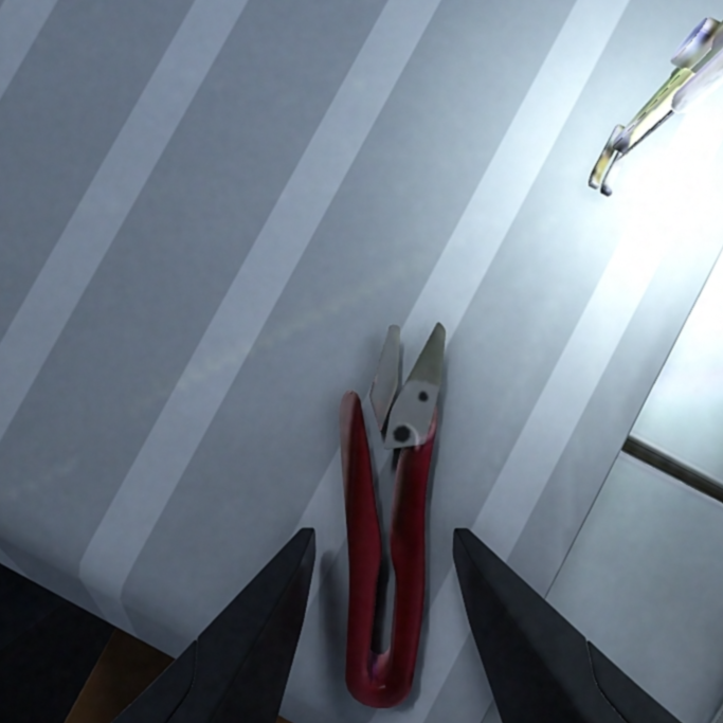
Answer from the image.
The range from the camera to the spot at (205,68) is 9.8cm.
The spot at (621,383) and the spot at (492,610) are 8.5cm apart.
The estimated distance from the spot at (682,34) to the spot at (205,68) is 17.4cm.
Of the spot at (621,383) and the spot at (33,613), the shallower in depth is the spot at (621,383).
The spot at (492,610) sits 5.0cm from the camera.
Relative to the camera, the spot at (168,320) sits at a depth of 9.3cm.
